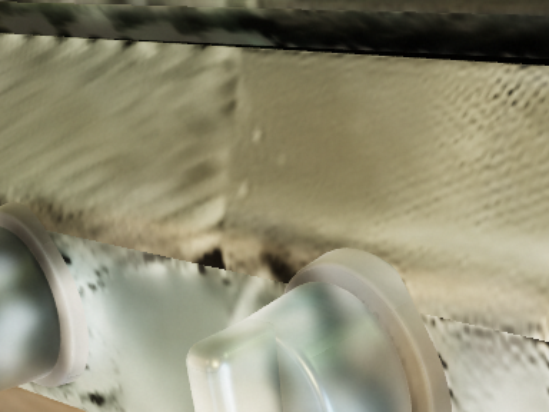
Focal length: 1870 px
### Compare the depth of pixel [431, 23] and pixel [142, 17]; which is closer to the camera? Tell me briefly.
Pixel [431, 23] is nearer.

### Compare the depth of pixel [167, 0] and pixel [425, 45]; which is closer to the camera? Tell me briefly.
Pixel [425, 45] is nearer.

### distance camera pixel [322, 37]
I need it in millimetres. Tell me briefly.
Estimated at 451 mm.

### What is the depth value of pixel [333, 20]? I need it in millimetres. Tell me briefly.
Close to 438 mm.

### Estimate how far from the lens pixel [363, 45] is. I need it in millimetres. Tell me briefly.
Maybe 442 mm.

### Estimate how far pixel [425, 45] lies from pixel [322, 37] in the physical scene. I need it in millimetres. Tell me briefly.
I'd say 36 mm.

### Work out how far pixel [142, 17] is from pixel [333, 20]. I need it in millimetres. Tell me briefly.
Just about 84 mm.

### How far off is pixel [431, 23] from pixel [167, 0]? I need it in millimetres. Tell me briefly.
Around 100 mm, point to point.

